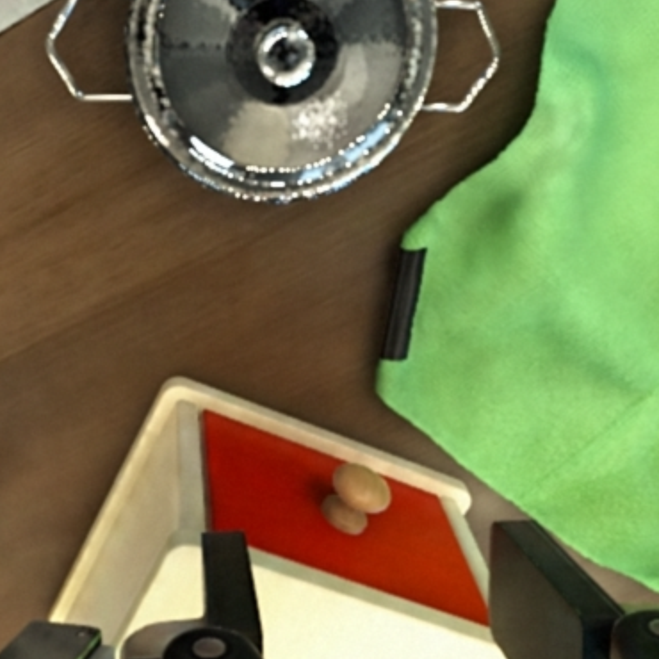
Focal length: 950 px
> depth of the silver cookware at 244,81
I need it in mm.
I'd estimate 308 mm.
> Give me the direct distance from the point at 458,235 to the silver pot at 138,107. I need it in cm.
They're about 13 cm apart.
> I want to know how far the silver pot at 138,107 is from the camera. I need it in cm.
Somewhere near 31 cm.
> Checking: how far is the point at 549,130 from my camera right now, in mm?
Estimated at 342 mm.
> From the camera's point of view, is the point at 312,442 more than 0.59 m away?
no
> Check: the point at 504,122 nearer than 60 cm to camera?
yes
